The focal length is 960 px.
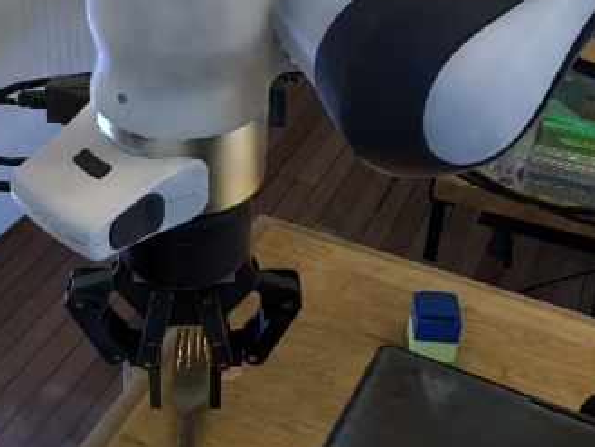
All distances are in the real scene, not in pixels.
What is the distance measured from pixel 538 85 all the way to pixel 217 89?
0.462 ft

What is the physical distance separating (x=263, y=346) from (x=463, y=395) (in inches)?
7.22

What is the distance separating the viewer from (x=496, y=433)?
40.2cm

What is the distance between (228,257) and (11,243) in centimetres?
182.2

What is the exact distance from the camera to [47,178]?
1.479 feet

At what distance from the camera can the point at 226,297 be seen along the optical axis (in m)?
0.553

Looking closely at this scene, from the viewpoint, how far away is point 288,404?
0.679m

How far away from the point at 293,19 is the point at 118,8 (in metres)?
0.078

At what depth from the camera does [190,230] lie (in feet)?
1.600

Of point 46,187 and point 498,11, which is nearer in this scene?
point 498,11

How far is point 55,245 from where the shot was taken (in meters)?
2.231

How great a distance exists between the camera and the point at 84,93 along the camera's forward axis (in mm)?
547

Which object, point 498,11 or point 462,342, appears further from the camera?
point 462,342

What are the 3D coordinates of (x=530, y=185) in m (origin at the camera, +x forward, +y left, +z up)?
(0.992, -0.238, 0.039)

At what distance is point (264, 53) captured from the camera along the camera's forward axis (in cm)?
45.7

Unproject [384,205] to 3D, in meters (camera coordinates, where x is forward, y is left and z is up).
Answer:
(2.459, -0.220, 0.047)
